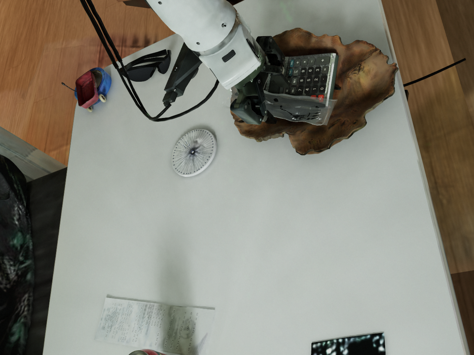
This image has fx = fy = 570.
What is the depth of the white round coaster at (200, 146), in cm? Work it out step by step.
Physical size ≈ 10.2 cm
Opposite edges: (177, 173), (210, 132)
Size in the image = √((210 − 177)² + (173 − 132)²) = 53 px
Depth = focal length × physical size / size in the image = 570 × 10.2 / 53 = 109.7 cm
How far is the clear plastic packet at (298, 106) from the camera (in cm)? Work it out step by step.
Physical size ≈ 4.7 cm
Opposite edges: (297, 121), (300, 95)
Size in the image = √((300 − 297)² + (121 − 95)²) = 26 px
Depth = focal length × physical size / size in the image = 570 × 4.7 / 26 = 103.0 cm
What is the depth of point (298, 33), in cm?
105.9
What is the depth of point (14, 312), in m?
1.474
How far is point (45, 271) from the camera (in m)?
1.515
